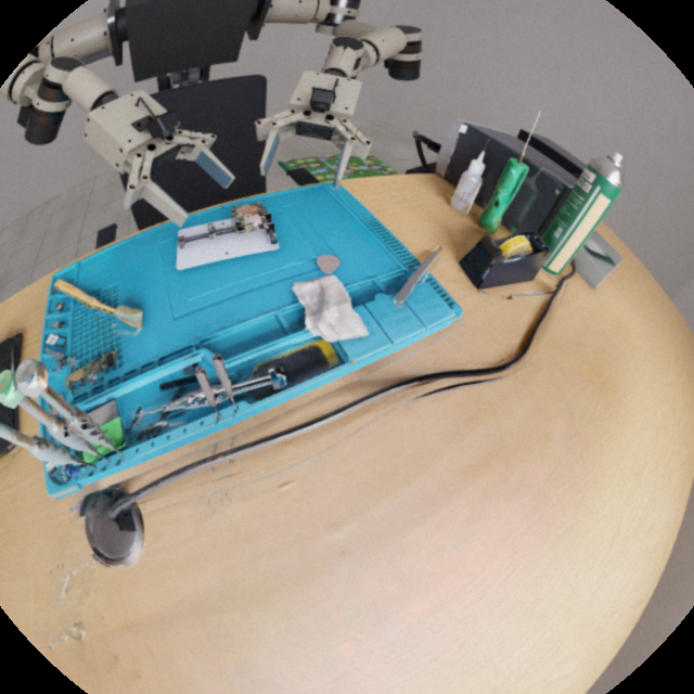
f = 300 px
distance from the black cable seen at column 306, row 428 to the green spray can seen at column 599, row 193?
approx. 46.1 cm
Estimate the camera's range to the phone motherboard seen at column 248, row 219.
approx. 32.1 cm
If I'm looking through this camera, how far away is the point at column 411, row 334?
approx. 27.1 cm
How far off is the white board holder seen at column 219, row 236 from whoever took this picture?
approx. 32.3 cm
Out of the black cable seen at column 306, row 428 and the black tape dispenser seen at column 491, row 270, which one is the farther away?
the black tape dispenser
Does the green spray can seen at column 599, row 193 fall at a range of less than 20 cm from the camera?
no
